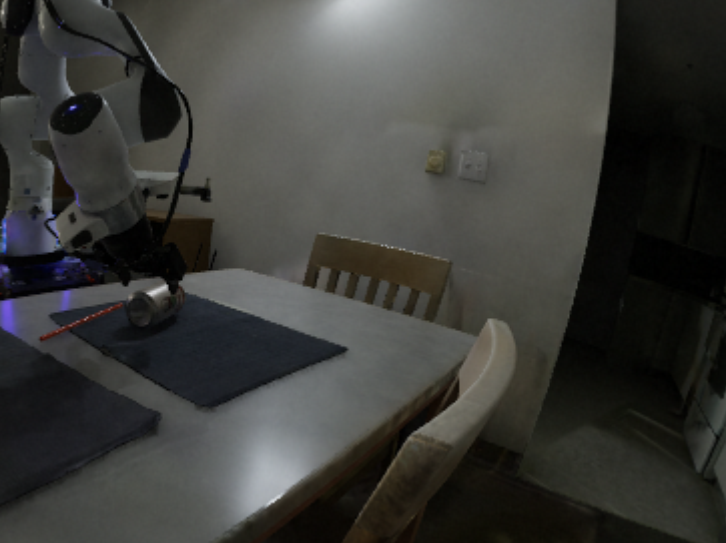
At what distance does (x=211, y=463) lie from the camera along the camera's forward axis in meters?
0.379

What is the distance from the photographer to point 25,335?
22.50 inches

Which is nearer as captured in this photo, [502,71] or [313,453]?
[313,453]

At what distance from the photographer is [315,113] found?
2168 millimetres

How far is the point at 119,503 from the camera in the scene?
0.961ft

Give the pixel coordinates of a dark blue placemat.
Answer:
(225, 343)

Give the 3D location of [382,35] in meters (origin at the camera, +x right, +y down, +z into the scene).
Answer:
(0.105, -1.110, 1.967)

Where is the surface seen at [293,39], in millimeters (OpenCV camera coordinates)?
(-334, -1236, 2205)

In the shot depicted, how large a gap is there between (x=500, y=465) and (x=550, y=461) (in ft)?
1.155

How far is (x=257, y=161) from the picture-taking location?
7.756ft

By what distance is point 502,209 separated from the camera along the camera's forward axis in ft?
5.805

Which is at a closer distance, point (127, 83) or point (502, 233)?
point (127, 83)

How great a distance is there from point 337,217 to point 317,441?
1.743 m

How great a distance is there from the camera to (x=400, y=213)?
198.9 centimetres

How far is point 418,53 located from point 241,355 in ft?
5.617

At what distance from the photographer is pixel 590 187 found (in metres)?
1.592

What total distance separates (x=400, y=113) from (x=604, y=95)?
0.867 metres

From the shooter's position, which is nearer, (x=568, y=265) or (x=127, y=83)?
(x=127, y=83)
